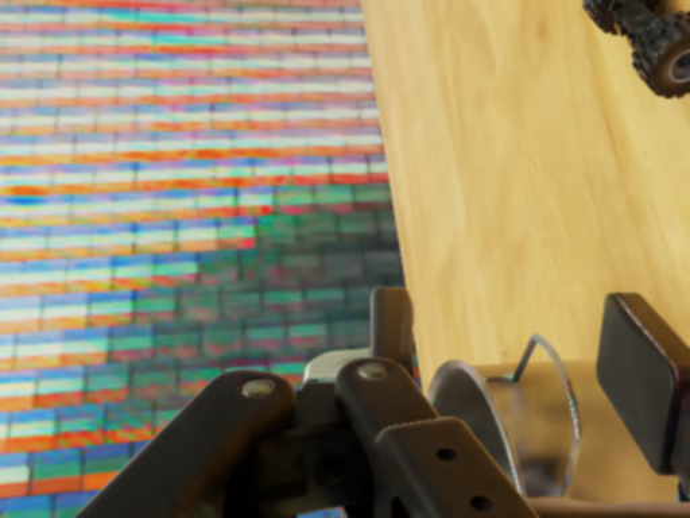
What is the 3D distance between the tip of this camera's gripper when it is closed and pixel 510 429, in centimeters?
3.1

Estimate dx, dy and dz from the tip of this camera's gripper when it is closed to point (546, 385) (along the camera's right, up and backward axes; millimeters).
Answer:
(19, -18, -31)

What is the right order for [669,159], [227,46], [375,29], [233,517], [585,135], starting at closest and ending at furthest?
[233,517], [669,159], [585,135], [375,29], [227,46]

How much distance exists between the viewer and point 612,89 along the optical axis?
0.844 feet

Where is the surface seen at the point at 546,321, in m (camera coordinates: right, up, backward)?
(0.084, -0.026, -0.315)

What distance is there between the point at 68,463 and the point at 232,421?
652 mm

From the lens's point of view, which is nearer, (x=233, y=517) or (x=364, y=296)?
(x=233, y=517)

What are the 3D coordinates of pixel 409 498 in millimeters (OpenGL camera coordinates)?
(8, -28, -90)

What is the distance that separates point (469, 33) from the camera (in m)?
0.40

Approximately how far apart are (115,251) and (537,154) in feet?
1.90

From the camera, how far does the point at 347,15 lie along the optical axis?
99.2 cm

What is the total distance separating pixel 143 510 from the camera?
88 mm

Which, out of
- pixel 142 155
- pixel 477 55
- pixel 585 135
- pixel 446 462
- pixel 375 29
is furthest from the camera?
pixel 142 155

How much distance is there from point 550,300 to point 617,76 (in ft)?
0.32

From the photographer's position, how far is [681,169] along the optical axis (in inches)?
8.69

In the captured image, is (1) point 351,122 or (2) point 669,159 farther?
(1) point 351,122

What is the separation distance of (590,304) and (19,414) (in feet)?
1.97

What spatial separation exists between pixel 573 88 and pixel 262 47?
722 millimetres

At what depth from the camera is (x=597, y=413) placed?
19.1 cm

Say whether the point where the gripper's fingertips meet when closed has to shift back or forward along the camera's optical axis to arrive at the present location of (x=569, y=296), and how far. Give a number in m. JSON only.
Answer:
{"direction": "forward", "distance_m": 0.125}

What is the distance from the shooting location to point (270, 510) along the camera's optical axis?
0.12 metres

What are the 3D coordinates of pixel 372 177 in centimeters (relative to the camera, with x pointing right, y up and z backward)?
(3.2, 9.5, -87.4)

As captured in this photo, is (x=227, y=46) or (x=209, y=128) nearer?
(x=209, y=128)

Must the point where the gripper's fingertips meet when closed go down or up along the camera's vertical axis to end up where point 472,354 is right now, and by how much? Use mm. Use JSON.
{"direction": "down", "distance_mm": 37}

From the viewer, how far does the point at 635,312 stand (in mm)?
151

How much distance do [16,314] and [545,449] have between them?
68.5 centimetres

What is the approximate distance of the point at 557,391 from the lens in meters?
0.20
